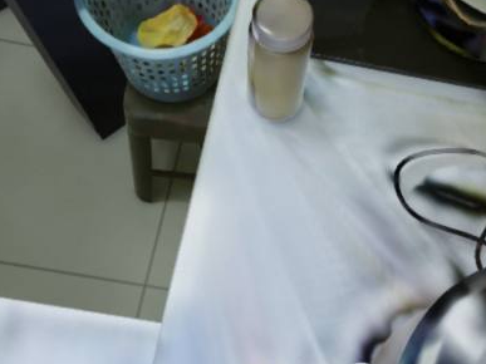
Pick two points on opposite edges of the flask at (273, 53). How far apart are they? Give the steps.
Real size ≈ 7.2 cm
Edges: (247, 52), (310, 56)
Size in the image = √((310 - 247)² + (56 - 52)²) = 63 px
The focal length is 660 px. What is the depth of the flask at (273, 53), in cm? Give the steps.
Depth = focal length · real size / size in the image = 660 · 7.2 / 63 = 75.4 cm
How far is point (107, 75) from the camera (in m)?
1.548
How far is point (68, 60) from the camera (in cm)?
140.2
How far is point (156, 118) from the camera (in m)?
1.320
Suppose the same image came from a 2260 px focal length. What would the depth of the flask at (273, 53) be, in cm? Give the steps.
Depth = focal length · real size / size in the image = 2260 · 7.2 / 63 = 258.3 cm
